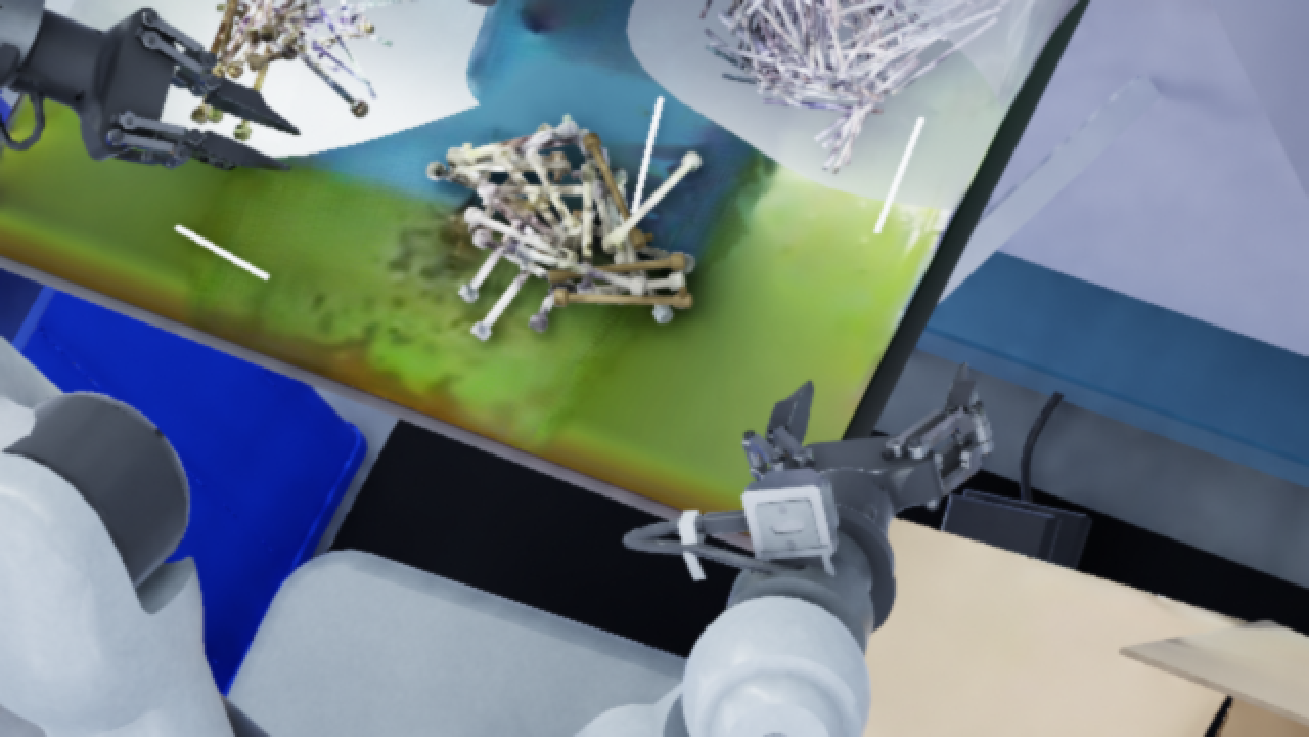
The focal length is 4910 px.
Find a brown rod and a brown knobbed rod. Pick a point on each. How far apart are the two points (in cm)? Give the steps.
Brown rod: pixel (637, 283), depth ≈ 292.1 cm
Brown knobbed rod: pixel (655, 299), depth ≈ 293.0 cm
Offset across the image ≈ 1.5 cm
Depth offset = 293.0 − 292.1 = 0.9 cm
Total distance = √(offset across the image² + depth offset²) = √(1.5² + 0.9²) = 1.7 cm
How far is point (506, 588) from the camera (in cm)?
386.2
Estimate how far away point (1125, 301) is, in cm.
372.2
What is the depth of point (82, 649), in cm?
240.0
